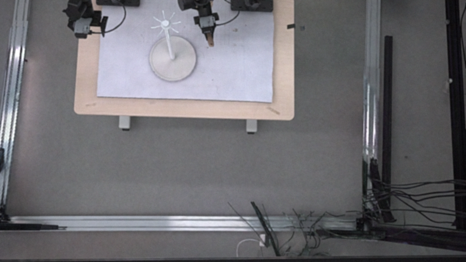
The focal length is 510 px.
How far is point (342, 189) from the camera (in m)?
2.942
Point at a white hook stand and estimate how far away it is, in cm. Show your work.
Pixel: (168, 53)
Opposite edges: (153, 45), (191, 45)
Apparent span = 191 - 153 = 38 px
Actual span: about 17.3 cm
Depth = focal length * actual span / apparent span = 510 * 17.3 / 38 = 232.2 cm
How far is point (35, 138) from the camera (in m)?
2.886
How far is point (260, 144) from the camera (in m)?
2.957
